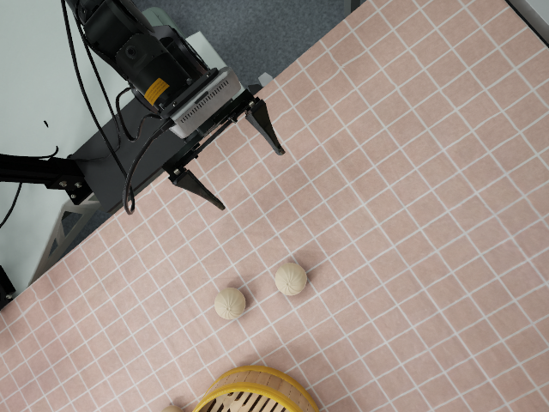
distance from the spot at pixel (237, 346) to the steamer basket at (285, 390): 108 mm
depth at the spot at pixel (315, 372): 542 mm
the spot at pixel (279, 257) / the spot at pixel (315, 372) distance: 197 mm
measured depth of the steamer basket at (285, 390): 511 mm
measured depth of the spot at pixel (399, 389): 515 mm
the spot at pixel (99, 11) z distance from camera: 358 mm
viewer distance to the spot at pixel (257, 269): 561 mm
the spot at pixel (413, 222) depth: 509 mm
